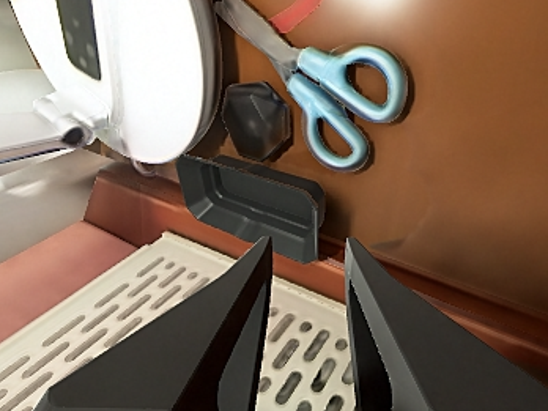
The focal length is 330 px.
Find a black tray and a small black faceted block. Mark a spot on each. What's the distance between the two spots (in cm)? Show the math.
Black tray: at (235, 192), depth ~ 24.7 cm
Small black faceted block: at (257, 129), depth ~ 19.2 cm
Gap in the image plane ~ 4.3 cm
Depth gap = 24.7 - 19.2 = 5.5 cm
Distance = sqrt(gap in the image plane**2 + depth gap**2) = sqrt(4.3**2 + 5.5**2) = 7.0 cm
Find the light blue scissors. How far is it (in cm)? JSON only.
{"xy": [260, 37], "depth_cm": 17.0}
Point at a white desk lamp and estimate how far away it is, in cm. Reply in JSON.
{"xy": [128, 27], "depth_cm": 18.1}
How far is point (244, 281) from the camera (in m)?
0.078
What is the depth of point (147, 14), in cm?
17.2
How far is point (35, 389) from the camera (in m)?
0.182
